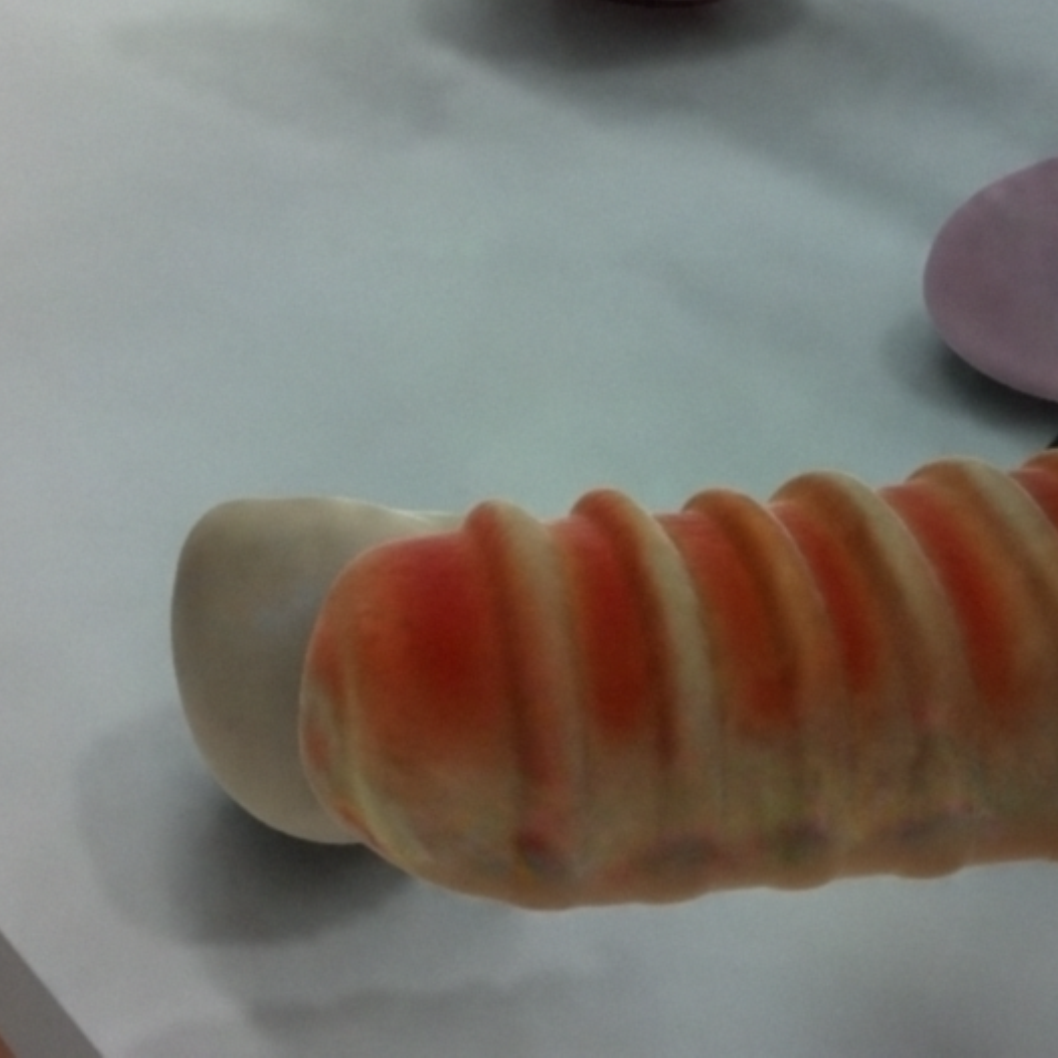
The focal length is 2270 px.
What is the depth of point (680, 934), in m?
0.355
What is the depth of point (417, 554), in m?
0.282
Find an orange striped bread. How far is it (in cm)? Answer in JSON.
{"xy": [1024, 624], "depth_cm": 27.3}
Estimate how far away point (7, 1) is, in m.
0.676
